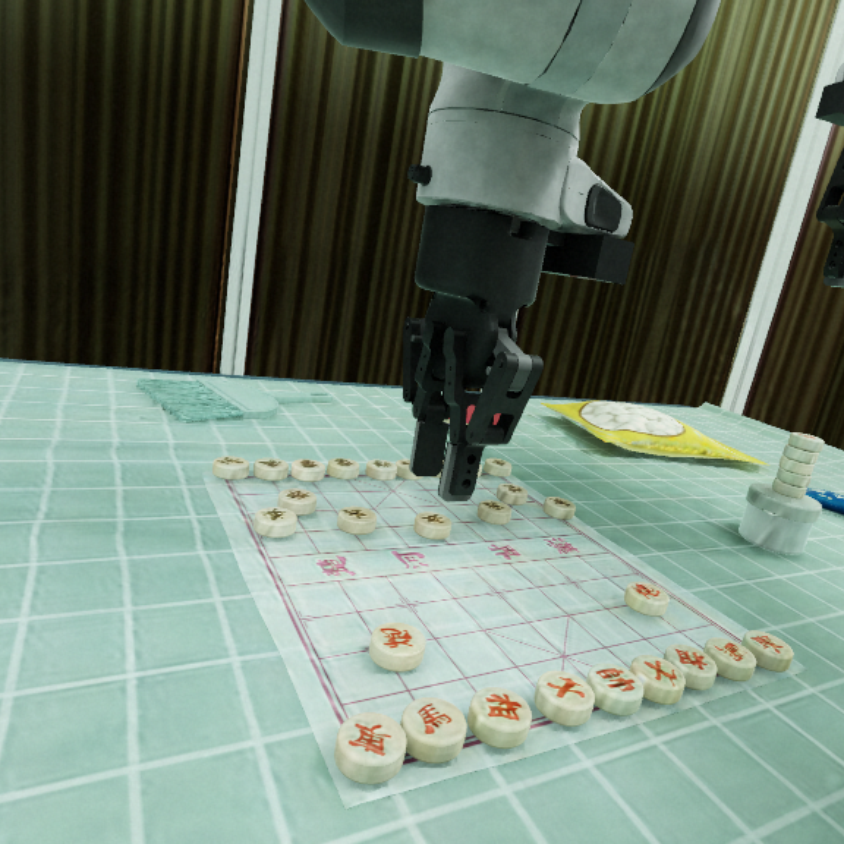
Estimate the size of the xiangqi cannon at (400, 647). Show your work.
Physical size ≈ 2.4 cm
Opposite edges: (370, 641), (424, 652)
Apparent size = √((424 - 370)² + (652 - 641)²) = 55 px
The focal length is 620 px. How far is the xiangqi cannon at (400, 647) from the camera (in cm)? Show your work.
Distance from the camera = focal length · physical size / apparent size = 620 · 2.4 / 55 = 27.1 cm
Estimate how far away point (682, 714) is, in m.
0.285
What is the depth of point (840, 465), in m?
0.912
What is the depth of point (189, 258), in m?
1.032
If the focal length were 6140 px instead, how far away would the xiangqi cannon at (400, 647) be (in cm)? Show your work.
Distance from the camera = focal length · physical size / apparent size = 6140 · 2.4 / 55 = 267.9 cm
